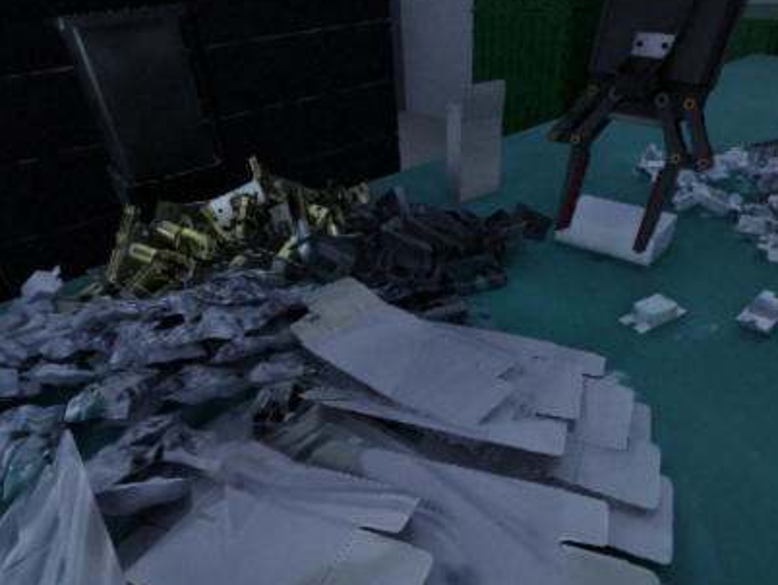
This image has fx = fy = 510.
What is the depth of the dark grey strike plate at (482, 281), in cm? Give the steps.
Actual size ≈ 6.1 cm
Edge pixels: (449, 280), (503, 269)
Size in the image = sqrt((503 - 449)^2 + (280 - 269)^2) = 55 px
Depth = focal length * actual size / size in the image = 510 * 6.1 / 55 = 56.6 cm
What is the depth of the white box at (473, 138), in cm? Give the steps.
Actual size ≈ 15.4 cm
Edge pixels: (470, 199), (477, 83)
Size in the image = sqrt((477 - 470)^2 + (199 - 83)^2) = 116 px
Depth = focal length * actual size / size in the image = 510 * 15.4 / 116 = 67.7 cm
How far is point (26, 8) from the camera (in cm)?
62.9
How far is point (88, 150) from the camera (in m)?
1.244
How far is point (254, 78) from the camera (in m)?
1.408
